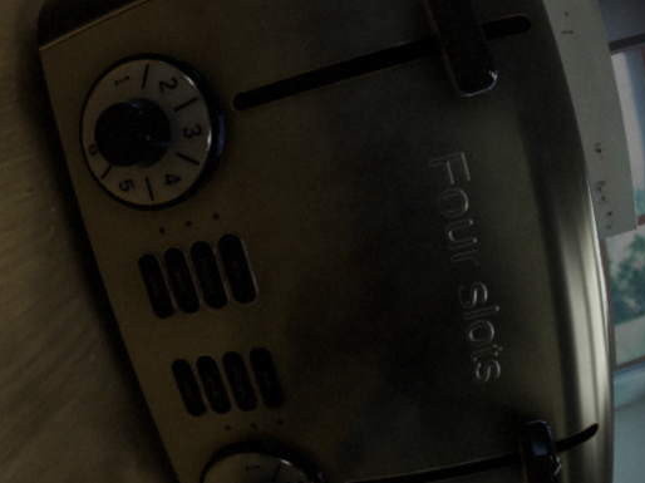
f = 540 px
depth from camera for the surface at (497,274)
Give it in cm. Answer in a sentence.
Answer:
The surface at (497,274) has a depth from the camera of 16 centimetres.
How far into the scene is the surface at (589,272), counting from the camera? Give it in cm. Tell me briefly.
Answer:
The depth of the surface at (589,272) is 16 centimetres.
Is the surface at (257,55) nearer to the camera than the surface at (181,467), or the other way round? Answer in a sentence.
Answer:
Comparing how far the surface at (181,467) and the surface at (257,55) are from the camera, the nearer is the surface at (257,55).
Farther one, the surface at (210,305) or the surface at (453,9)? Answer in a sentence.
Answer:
Of the surface at (210,305) and the surface at (453,9), the more distant from the viewpoint is the surface at (210,305).
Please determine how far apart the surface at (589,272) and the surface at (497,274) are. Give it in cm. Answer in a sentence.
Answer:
The distance separating the surface at (589,272) and the surface at (497,274) is roughly 3 centimetres.
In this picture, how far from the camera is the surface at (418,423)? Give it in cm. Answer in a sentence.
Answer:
Seen from the camera, the surface at (418,423) lies at a depth of 18 centimetres.
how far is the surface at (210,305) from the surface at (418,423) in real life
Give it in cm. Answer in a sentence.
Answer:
The vector from the surface at (418,423) to the surface at (210,305) has a length of 8 centimetres.
